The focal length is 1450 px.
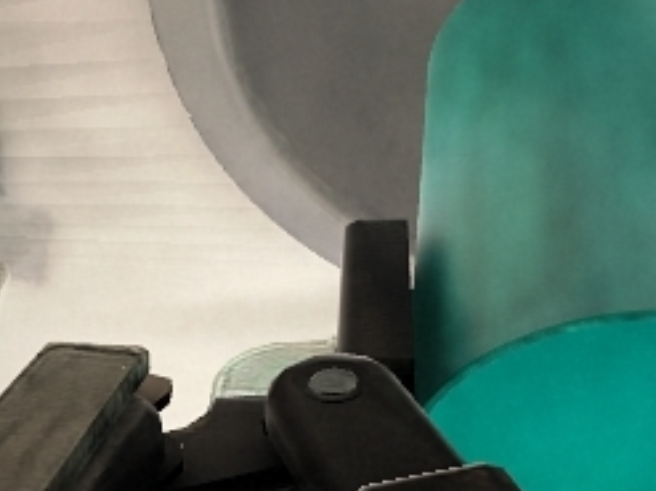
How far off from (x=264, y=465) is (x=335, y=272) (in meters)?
0.155

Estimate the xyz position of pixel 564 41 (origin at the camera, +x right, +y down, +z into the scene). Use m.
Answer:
(0.028, -0.024, 0.170)

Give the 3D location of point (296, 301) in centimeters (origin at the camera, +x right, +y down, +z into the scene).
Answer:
(-0.6, 1.1, 28.1)

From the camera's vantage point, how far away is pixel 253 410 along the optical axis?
131mm

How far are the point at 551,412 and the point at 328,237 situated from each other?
90mm

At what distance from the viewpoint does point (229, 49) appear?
0.237m

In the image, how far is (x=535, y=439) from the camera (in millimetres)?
178

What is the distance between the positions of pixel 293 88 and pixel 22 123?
0.159 feet

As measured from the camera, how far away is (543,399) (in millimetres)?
183

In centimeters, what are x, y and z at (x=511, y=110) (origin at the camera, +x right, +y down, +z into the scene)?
(2.1, -1.5, 16.4)

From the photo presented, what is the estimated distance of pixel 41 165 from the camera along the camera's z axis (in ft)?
0.847

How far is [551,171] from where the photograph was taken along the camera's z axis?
0.152m

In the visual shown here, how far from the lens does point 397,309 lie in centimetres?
14.3

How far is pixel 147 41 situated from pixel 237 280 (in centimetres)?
5.7

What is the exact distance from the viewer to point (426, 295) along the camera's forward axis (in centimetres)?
15.6

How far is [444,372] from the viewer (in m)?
0.142
